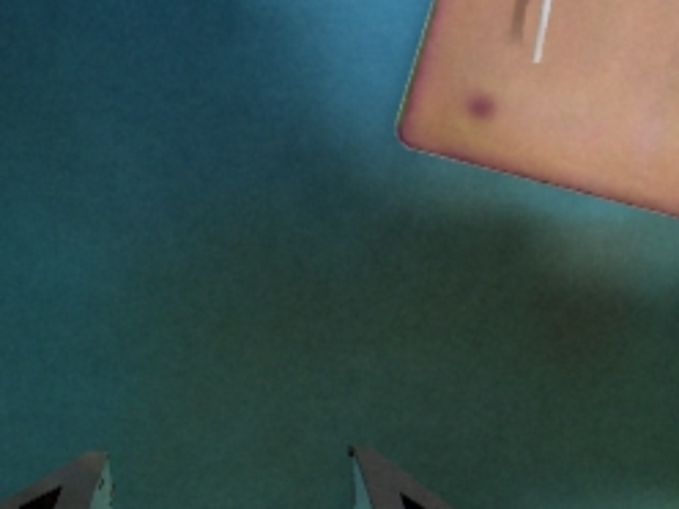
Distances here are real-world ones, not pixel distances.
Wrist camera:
| the point at (406,354)–the point at (417,187) distance | 1.6 cm |
| the point at (135,452) depth (from camera) | 14.7 cm |
| the point at (349,154) depth (from camera) | 13.8 cm |
| range to the point at (406,354) | 14.5 cm |
| farther object (the point at (570,310) | the point at (97,502)) | the point at (570,310) |
| range the point at (570,310) to the point at (97,502) | 5.4 cm |
| estimated 3D distance, the point at (135,452) to the point at (349,154) | 3.6 cm |
| the point at (401,436) depth | 14.8 cm |
